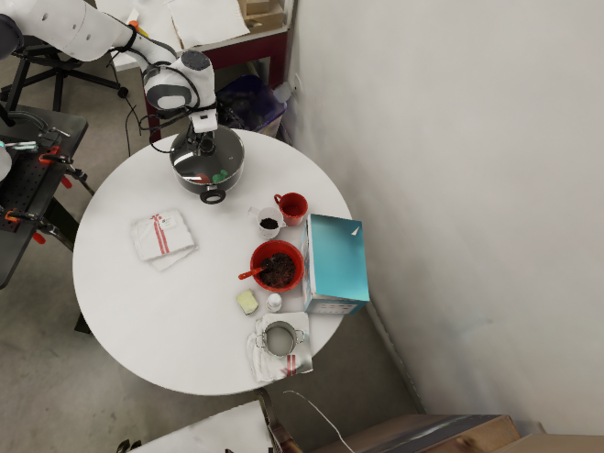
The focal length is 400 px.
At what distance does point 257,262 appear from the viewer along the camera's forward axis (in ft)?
3.999

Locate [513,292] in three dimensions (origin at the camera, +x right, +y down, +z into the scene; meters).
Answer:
(0.527, 0.164, 1.100)

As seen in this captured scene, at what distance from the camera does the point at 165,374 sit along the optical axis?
107.2 cm

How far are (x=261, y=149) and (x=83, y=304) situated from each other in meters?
0.783

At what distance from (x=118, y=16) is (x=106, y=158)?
82.0 centimetres

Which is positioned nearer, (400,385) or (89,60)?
(89,60)

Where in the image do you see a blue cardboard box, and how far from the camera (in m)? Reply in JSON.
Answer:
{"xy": [336, 248], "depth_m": 1.105}

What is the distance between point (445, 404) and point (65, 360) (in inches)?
63.72

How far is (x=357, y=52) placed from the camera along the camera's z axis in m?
1.379

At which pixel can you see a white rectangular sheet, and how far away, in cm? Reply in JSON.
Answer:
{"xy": [226, 20], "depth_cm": 155.6}

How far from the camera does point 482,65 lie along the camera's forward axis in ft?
3.100

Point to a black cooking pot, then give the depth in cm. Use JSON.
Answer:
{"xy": [196, 189], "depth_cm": 124.7}

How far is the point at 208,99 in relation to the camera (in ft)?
3.288

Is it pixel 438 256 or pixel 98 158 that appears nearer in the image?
pixel 438 256

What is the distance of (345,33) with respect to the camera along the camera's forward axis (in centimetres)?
141.1

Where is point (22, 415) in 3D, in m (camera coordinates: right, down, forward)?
(-1.206, 0.814, 1.583)

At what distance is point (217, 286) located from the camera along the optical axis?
119.6 centimetres

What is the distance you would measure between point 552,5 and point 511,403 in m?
1.046

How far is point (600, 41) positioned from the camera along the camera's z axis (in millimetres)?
721

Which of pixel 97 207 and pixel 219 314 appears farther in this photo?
pixel 97 207

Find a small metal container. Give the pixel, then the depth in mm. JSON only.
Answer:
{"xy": [280, 336], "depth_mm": 1153}
